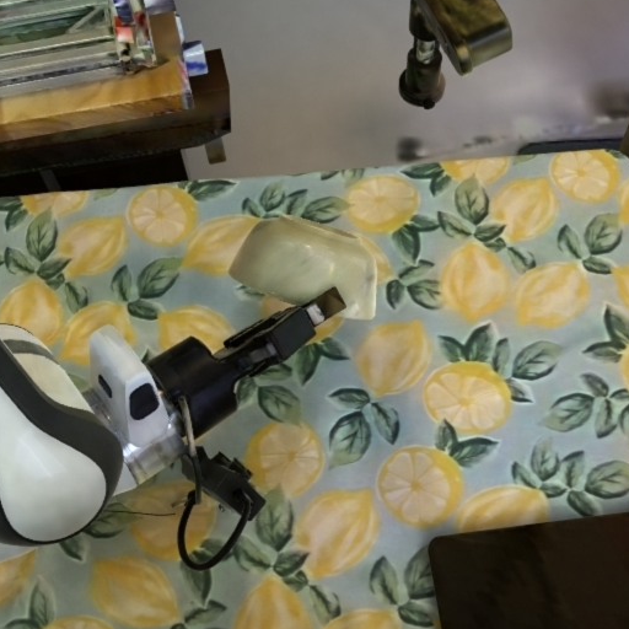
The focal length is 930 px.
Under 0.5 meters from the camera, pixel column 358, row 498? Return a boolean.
false

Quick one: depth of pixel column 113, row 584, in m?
0.811

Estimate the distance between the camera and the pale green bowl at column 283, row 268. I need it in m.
0.808

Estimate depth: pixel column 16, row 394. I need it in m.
0.548

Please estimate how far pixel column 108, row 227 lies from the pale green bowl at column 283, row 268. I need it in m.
0.271

